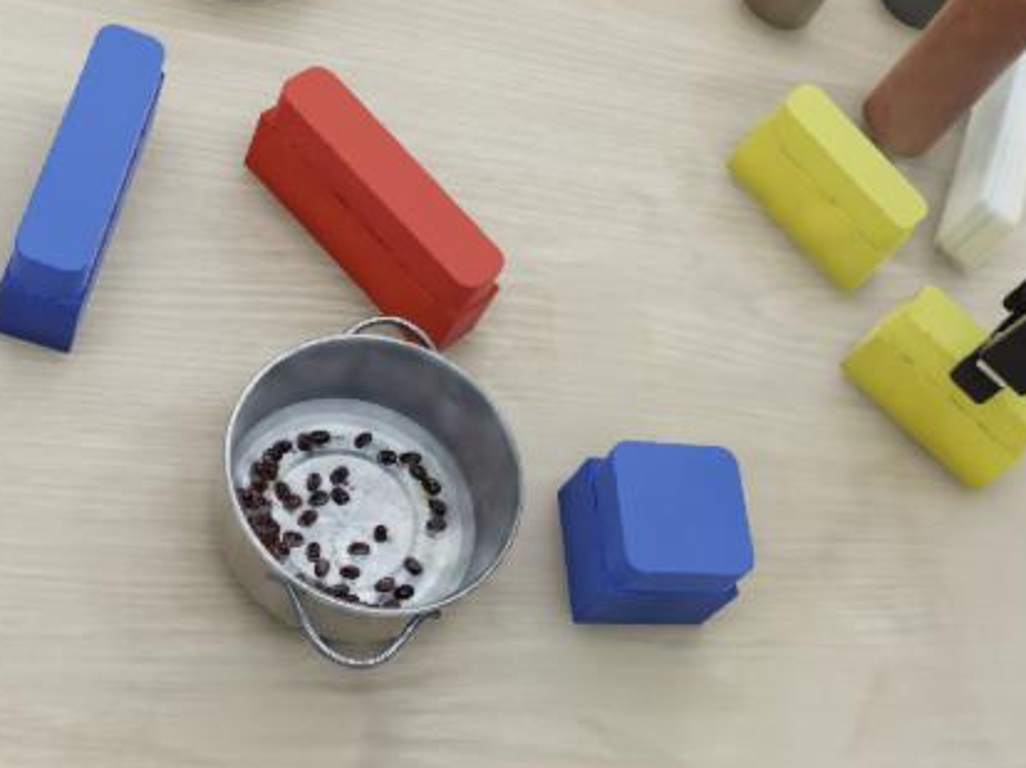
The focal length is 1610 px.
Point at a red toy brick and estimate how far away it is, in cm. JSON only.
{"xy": [348, 154], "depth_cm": 68.8}
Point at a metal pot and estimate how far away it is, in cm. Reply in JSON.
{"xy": [387, 405], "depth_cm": 69.4}
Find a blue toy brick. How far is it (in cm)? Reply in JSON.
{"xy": [677, 536], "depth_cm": 66.7}
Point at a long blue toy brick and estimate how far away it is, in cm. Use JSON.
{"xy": [48, 276], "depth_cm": 61.5}
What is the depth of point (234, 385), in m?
0.684
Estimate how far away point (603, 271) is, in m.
0.791
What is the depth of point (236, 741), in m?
0.617
